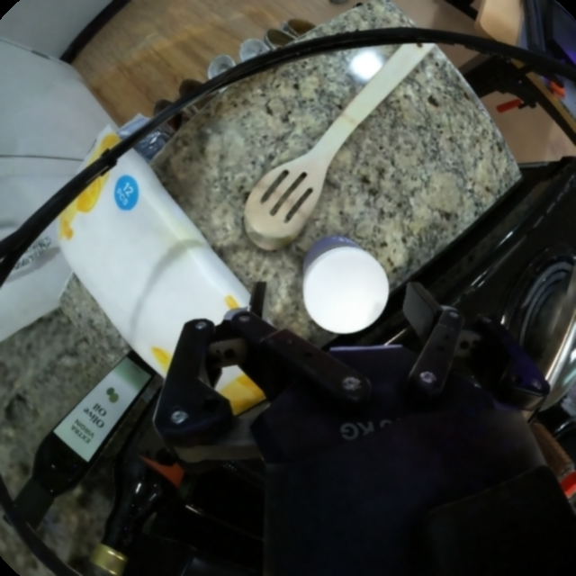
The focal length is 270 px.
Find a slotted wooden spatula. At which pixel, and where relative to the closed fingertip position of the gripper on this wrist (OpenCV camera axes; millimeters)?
[401,62], offset (87, -233, 22)

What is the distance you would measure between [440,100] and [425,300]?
241 millimetres

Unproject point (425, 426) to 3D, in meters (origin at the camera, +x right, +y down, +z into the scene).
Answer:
(0.025, 0.025, 0.041)

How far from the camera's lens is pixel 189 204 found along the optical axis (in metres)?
0.258

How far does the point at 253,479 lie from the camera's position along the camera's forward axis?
28.0cm

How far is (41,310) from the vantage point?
28.3 centimetres

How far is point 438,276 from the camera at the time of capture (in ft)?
0.801

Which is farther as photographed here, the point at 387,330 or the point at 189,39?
the point at 189,39

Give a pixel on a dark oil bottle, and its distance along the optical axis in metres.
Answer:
(116, 400), 0.236 metres

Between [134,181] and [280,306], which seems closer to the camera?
[134,181]

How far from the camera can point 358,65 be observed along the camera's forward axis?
206 mm

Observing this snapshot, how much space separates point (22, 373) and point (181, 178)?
11.72 inches

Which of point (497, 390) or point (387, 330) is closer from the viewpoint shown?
point (497, 390)

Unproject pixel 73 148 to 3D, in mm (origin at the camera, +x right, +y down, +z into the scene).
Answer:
(-617, -399, 534)

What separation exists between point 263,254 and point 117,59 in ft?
4.969

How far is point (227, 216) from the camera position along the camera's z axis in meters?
0.261

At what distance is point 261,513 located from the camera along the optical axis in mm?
263

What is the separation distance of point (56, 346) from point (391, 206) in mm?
445

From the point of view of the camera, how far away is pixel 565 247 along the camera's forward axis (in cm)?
19.5
